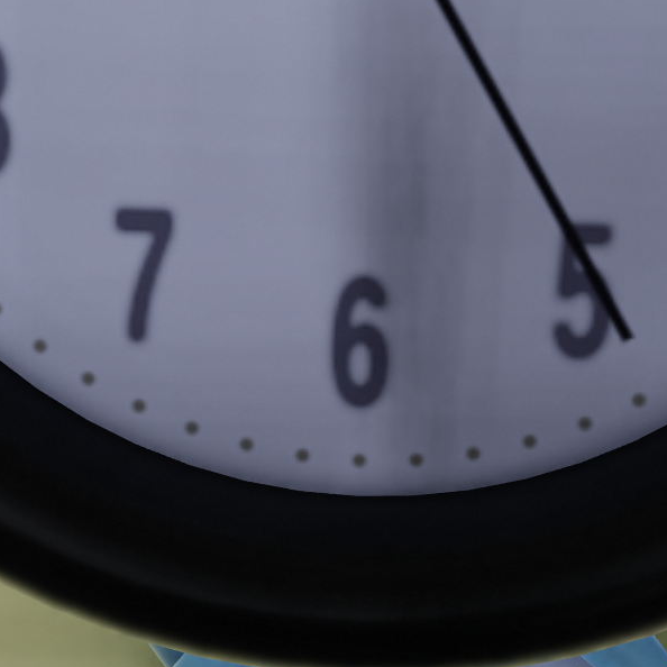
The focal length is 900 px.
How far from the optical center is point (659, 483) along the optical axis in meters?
0.048

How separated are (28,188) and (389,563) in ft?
0.097

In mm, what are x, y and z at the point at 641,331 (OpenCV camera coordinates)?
(18, 0, 52)

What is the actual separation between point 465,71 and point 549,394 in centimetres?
1.9

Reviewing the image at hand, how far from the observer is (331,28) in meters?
0.050

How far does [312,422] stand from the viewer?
0.053m

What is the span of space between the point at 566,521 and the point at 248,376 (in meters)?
0.020

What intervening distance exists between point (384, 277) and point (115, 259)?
0.016m

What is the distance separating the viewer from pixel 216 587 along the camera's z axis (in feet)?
0.159

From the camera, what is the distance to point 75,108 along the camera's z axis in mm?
51

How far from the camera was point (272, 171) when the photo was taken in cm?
5.1

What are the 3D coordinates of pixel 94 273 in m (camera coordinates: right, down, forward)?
(-0.014, -0.004, 0.053)

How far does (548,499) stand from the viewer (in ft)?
0.167

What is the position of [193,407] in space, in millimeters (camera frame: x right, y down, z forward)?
(-8, 4, 54)

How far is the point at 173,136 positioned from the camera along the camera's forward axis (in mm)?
51

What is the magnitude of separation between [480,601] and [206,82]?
0.105 ft

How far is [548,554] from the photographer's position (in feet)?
0.158
